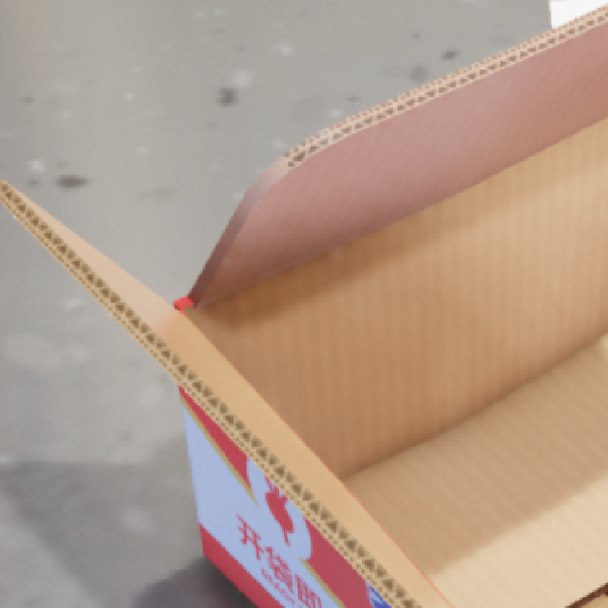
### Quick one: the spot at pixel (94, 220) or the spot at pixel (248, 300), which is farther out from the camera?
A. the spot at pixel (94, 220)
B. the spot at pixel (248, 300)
A.

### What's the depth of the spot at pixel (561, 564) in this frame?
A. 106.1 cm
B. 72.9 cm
B.

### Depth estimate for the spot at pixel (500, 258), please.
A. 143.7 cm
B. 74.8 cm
B.

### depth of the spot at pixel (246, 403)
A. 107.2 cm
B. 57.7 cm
B.

